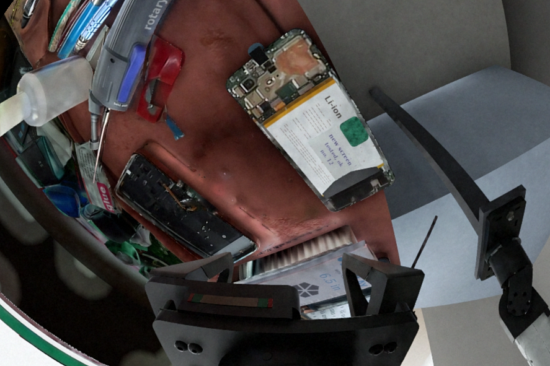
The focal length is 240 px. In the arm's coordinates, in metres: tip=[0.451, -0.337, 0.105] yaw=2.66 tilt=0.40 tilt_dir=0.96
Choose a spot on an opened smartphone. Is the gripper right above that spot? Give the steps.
Opened smartphone: at (281, 67)
Spot straight below the gripper: (292, 197)
Error right in the image ≈ -0.008 m
Error up in the image ≈ 0.125 m
Image right, in the arm's axes = (cos(yaw), sin(yaw)) = (cos(2.66), sin(2.66)) = (-0.886, 0.463)
Image up, in the arm's axes = (-sin(yaw), cos(yaw)) = (-0.463, -0.886)
Move = error right × image right + error up × image up = -0.008 × (-0.886, 0.463) + 0.125 × (-0.463, -0.886) = (-0.051, -0.114) m
Target = tip + move = (0.451, -0.337) + (-0.051, -0.114) = (0.400, -0.451) m
Distance to move = √((-0.051)² + (-0.114)²) = 0.125 m
Lined up (within 0.02 m)? 0.125 ≥ 0.02, so no
